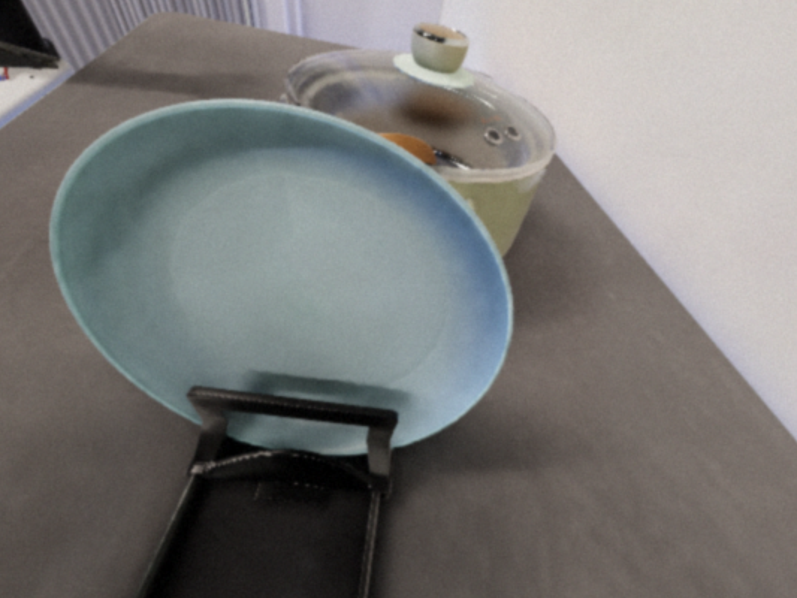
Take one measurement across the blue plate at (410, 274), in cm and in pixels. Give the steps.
Physical size ≈ 18.9 cm
Edge pixels: (49, 240), (512, 298)
Size in the image = √((512 − 49)² + (298 − 240)²) = 467 px
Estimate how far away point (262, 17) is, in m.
1.250
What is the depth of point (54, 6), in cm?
112.3
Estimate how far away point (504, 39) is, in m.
0.820
